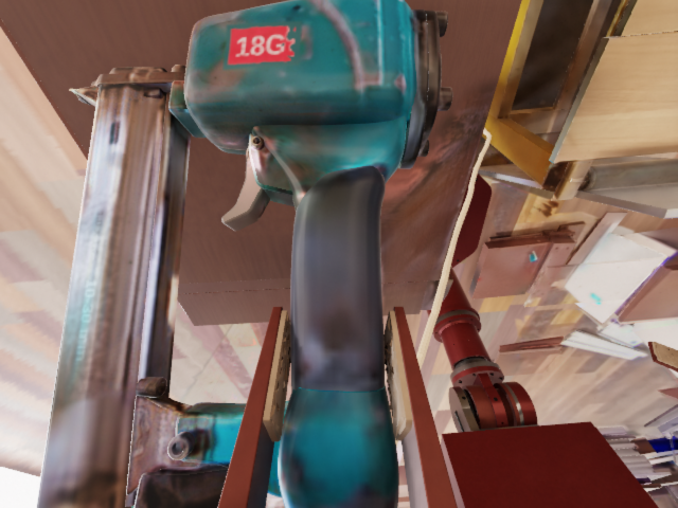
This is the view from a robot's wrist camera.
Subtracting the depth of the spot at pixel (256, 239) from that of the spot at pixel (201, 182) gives -4.6 centimeters.
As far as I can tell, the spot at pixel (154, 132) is 13.0 centimeters from the camera.
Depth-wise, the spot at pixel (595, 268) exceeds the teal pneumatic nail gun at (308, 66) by 126.1 centimeters.
